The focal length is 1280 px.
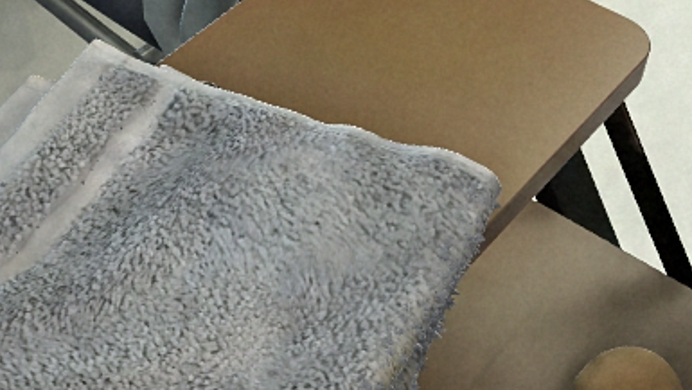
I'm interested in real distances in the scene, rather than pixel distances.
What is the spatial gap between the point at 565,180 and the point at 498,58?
13.7cm

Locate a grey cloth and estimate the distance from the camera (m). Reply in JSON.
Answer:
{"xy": [114, 360], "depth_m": 0.384}

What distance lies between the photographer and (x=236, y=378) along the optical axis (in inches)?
15.19

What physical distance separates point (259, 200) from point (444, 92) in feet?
0.36

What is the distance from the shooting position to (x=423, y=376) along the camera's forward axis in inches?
22.09

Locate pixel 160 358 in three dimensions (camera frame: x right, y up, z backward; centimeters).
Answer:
(-5.6, -5.0, -38.8)

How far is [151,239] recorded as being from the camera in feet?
1.35

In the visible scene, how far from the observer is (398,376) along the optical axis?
1.279 ft

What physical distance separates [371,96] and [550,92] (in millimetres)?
70

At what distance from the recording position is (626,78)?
19.90 inches

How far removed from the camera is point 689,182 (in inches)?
64.54

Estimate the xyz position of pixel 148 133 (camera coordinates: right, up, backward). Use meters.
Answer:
(-0.071, 0.022, -0.456)

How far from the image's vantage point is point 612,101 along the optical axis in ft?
1.65

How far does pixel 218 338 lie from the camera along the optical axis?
39.5 centimetres
